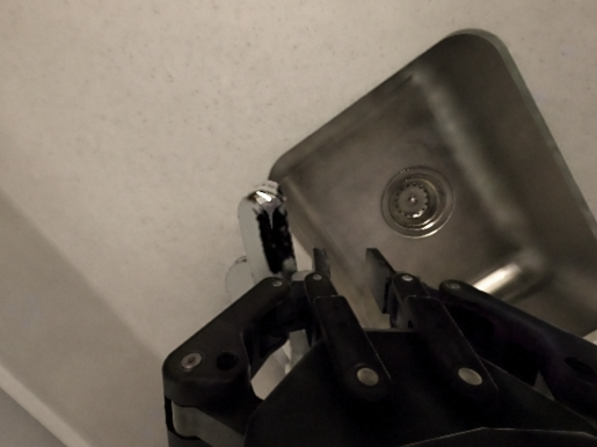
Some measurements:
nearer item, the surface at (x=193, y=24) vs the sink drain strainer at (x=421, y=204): The surface at (x=193, y=24).
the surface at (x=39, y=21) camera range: 22cm.
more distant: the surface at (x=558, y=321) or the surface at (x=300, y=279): The surface at (x=558, y=321).
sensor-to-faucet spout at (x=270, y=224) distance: 13cm.
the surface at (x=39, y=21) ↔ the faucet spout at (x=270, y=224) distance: 30cm.
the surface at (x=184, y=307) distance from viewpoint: 31cm.
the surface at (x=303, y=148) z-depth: 40cm.
